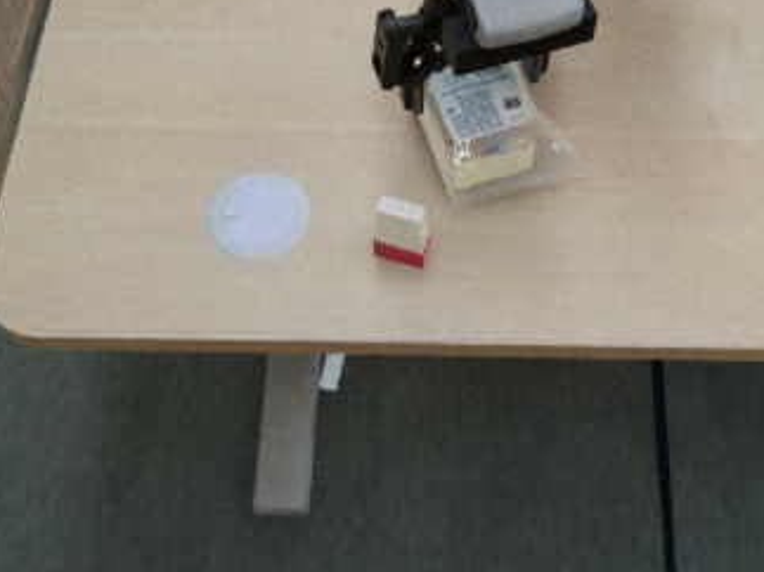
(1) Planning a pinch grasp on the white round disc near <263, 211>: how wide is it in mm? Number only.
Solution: 77
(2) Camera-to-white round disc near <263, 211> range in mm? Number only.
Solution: 825
